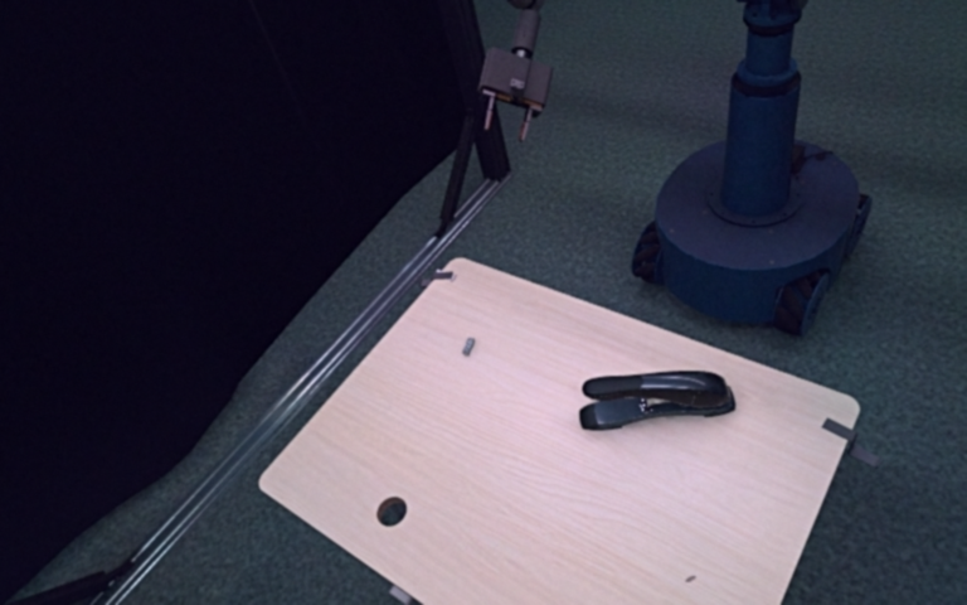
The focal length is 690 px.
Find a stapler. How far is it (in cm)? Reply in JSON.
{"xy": [705, 401], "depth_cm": 107.5}
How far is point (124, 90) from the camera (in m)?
1.68
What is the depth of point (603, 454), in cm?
109.5
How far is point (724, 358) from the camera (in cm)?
116.6
